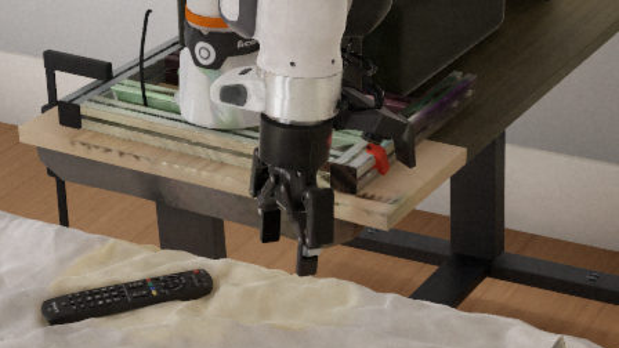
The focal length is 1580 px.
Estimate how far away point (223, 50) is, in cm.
219.7
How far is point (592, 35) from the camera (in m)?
2.668
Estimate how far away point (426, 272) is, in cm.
345.8
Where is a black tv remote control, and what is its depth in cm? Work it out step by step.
Pixel: (84, 307)
Opposite edges: (41, 314), (212, 281)
Apparent span = sqrt((212 - 41)**2 + (314 - 281)**2) = 174 px
True span ~ 21.6 cm
Depth = focal length * true span / apparent span = 1580 * 21.6 / 174 = 196.1 cm
